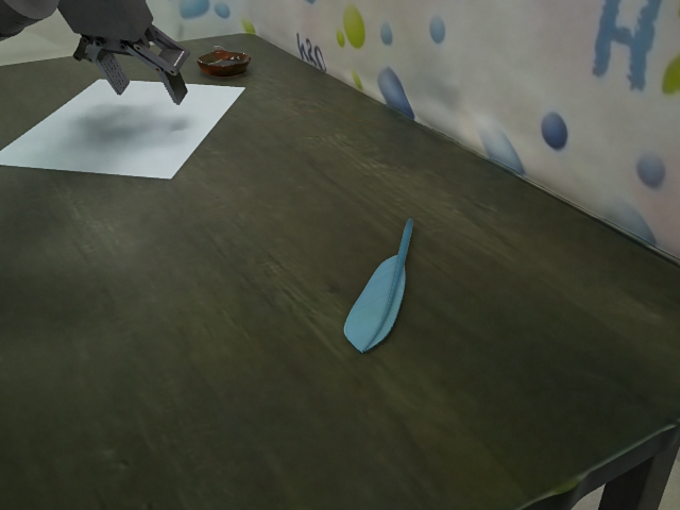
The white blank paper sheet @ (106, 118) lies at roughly 91 cm from the camera.
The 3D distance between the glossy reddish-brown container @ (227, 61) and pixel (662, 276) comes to 70 cm.
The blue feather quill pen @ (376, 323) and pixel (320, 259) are 10 cm apart.
